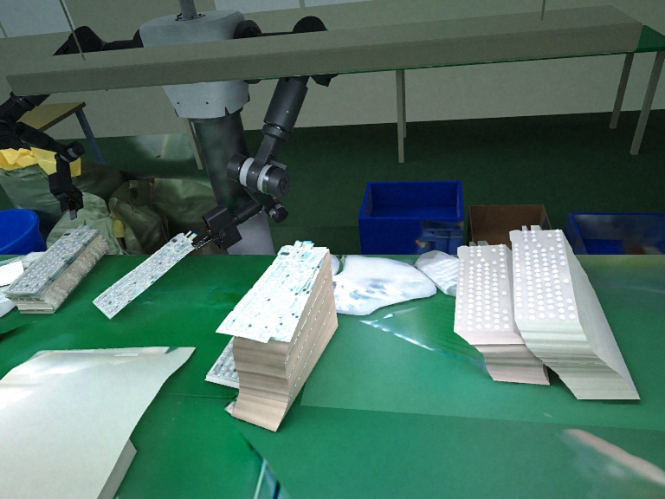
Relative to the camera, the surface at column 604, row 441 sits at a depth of 95.5 cm.
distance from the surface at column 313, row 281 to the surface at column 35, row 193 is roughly 208.5 cm
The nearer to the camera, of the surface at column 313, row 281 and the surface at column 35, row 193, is the surface at column 313, row 281.
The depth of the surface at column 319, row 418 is 107.4 cm.
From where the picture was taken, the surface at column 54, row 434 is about 103.2 cm away.
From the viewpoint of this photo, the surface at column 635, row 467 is 90.7 cm away.
